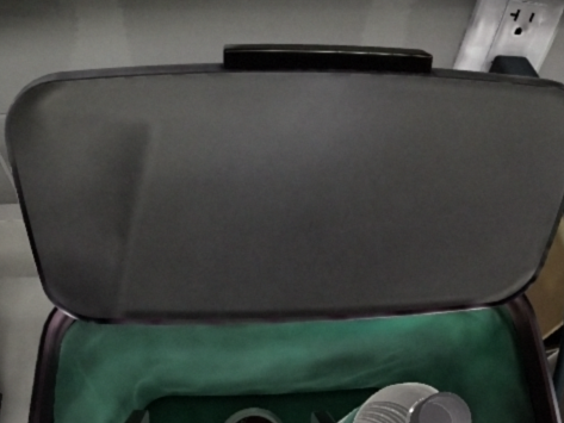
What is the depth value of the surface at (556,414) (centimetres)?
~18.5 centimetres
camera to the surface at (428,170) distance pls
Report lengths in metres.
~0.173 metres
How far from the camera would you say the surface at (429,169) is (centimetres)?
~17.3 centimetres
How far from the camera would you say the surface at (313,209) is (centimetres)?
~17.6 centimetres
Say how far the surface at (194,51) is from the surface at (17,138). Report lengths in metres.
~0.143 metres
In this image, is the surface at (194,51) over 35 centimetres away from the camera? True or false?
false
